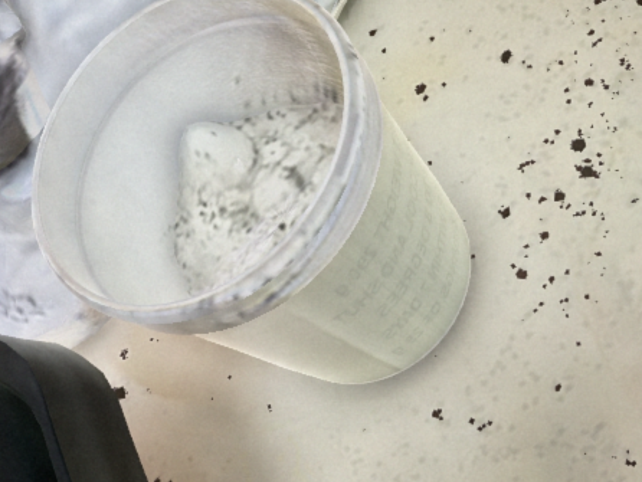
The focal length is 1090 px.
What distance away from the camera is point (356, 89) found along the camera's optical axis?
10.04 inches

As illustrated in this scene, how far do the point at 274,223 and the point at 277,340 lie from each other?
4.2cm

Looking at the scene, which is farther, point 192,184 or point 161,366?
point 161,366

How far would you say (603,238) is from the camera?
0.326 m

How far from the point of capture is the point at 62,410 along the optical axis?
0.196 metres

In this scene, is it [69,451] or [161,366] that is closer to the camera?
[69,451]

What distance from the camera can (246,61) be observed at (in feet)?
1.036

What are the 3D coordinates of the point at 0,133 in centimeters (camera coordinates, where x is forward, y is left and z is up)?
(36.6, 10.5, 3.5)

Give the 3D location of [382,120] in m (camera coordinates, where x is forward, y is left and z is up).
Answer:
(0.267, -0.015, 0.030)

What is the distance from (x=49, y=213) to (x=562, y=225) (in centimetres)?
15.2

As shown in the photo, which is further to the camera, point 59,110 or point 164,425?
point 164,425

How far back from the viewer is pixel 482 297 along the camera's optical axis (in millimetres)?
337

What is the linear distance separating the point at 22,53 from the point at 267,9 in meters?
0.083

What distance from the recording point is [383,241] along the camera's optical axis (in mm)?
278

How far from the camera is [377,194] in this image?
26.8 cm

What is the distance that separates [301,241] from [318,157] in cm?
7.6

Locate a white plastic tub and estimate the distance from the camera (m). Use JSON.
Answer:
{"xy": [326, 265], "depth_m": 0.258}

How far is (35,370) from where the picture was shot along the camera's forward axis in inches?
7.82
